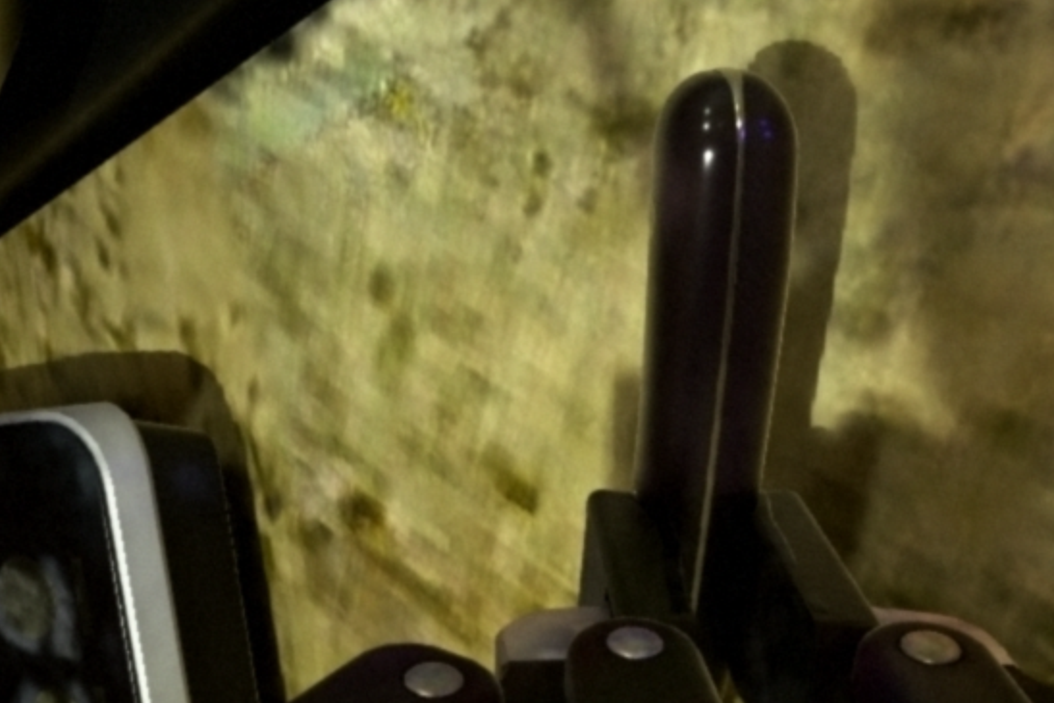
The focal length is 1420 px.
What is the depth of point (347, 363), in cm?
26.8
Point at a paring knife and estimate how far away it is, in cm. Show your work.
Position in the image: (704, 316)
Opposite edges: (641, 379), (774, 388)
Size in the image = √((774 - 641)² + (388 - 379)²) = 133 px
Actual size ≈ 1.4 cm
Depth = focal length × actual size / size in the image = 1420 × 1.4 / 133 = 14.9 cm
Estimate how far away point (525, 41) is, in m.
0.208
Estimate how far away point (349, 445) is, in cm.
27.4
